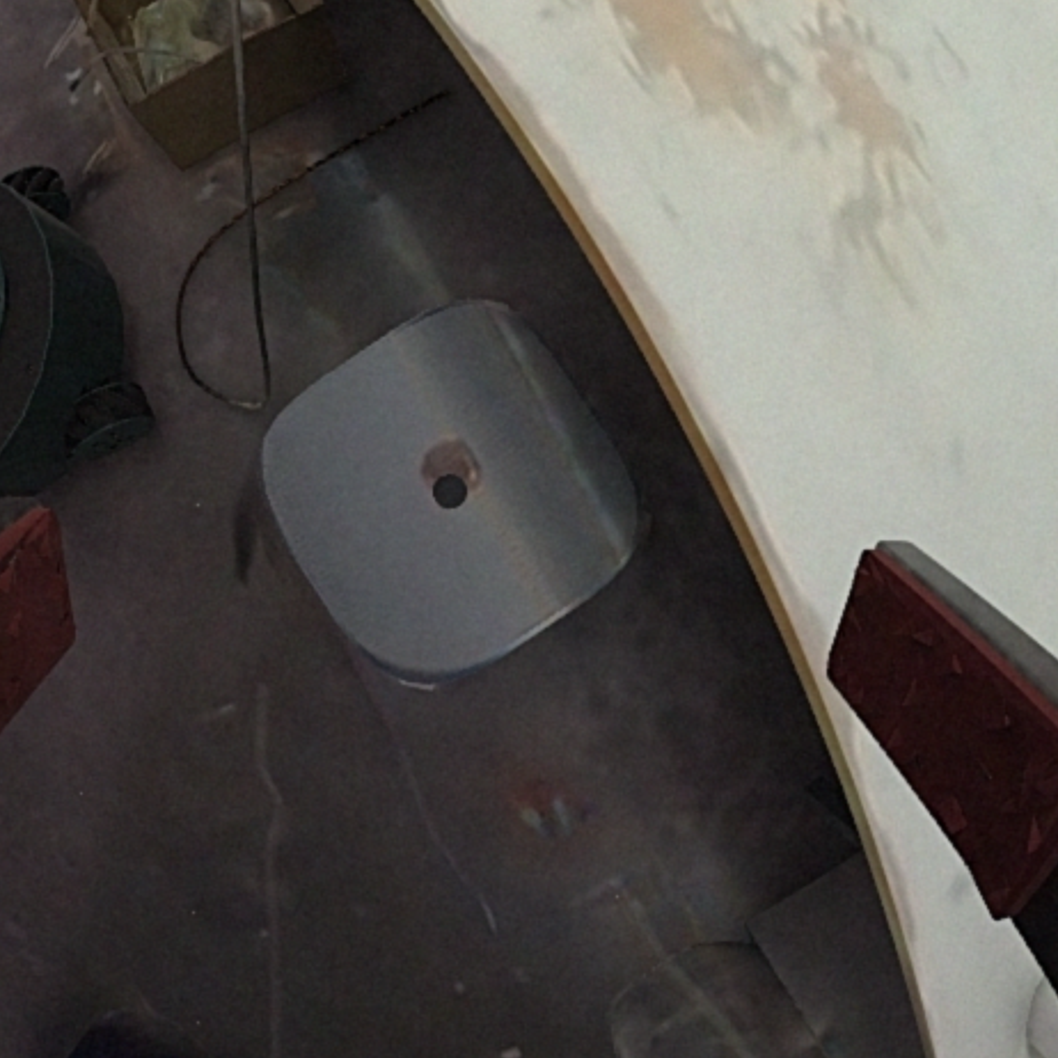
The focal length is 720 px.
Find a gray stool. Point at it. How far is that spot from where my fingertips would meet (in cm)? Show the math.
Where the fingertips would meet: pixel (461, 605), depth ≈ 7.3 cm
Gray stool: pixel (388, 461), depth ≈ 59.3 cm
Forward = object depth − fingertip depth = 59.3 − 7.3 = 52.0 cm
Right of the fingertips ≈ -3.5 cm
Down from the fingertips ≈ -3.2 cm
Straight-line distance = √(forward² + right² + down²) = √(52.0² + (-3.5)² + (-3.2)²) = 52.2 cm
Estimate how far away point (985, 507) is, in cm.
24.6
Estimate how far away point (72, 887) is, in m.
1.068
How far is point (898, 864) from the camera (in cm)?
24.5
